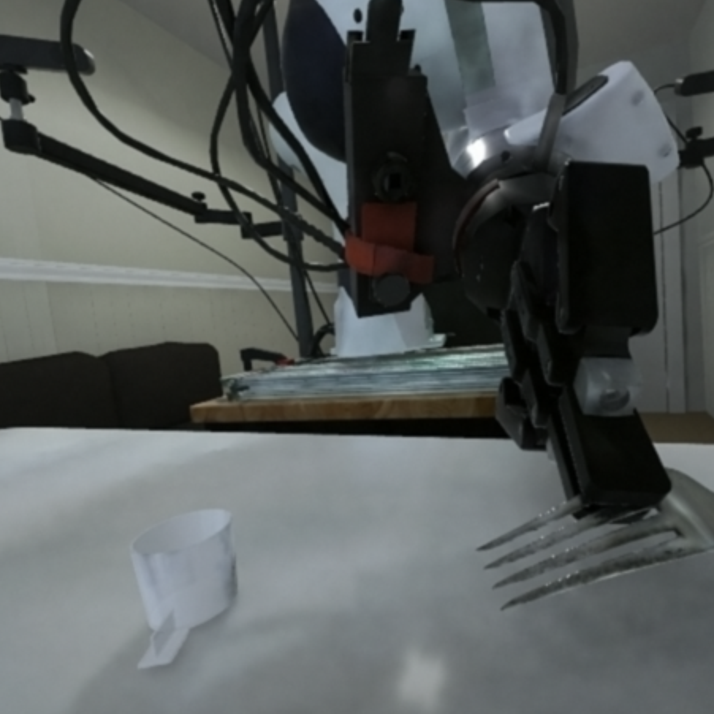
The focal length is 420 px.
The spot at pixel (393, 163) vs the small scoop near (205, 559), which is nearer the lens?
The small scoop near (205, 559).
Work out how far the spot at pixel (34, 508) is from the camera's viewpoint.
304 mm.
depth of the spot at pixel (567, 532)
104 mm.
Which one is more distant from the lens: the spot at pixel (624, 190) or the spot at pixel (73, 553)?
The spot at pixel (73, 553).
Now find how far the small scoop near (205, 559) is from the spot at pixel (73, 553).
117 mm.
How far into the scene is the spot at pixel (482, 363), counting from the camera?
534 mm.
